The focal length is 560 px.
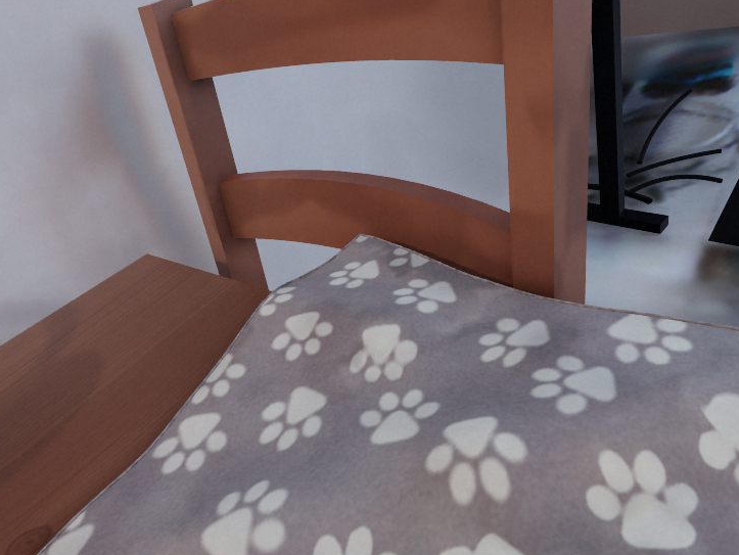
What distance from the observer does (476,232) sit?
1.014 feet

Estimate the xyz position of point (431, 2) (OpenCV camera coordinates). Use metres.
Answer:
(0.030, -0.135, 0.271)

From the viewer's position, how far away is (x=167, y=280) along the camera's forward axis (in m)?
0.391

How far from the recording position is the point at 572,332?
0.765ft

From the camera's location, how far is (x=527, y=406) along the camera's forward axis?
0.199 meters

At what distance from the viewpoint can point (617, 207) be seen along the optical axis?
1.512m

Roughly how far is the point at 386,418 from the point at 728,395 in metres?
0.120

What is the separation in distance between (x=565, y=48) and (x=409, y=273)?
0.134 m

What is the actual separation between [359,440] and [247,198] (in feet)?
0.954

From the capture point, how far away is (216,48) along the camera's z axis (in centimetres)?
40.3

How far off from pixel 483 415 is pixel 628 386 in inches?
2.04

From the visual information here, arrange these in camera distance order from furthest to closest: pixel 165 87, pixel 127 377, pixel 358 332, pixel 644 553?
pixel 165 87 → pixel 127 377 → pixel 358 332 → pixel 644 553

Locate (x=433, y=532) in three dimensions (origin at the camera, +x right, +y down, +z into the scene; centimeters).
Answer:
(2.1, 8.2, 17.9)

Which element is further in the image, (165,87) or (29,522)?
(165,87)

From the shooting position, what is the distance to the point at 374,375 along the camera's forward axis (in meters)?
0.248

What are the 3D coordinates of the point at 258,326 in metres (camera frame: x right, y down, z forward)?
(-0.059, 0.026, 0.293)

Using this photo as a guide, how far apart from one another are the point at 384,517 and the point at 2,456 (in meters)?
0.216

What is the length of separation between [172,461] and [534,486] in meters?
0.151

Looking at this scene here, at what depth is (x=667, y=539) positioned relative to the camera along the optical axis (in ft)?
0.529

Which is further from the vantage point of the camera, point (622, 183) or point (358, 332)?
point (622, 183)

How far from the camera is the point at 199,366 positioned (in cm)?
30.0

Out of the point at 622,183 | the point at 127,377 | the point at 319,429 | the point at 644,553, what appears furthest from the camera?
the point at 622,183

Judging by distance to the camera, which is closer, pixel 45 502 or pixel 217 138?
pixel 45 502
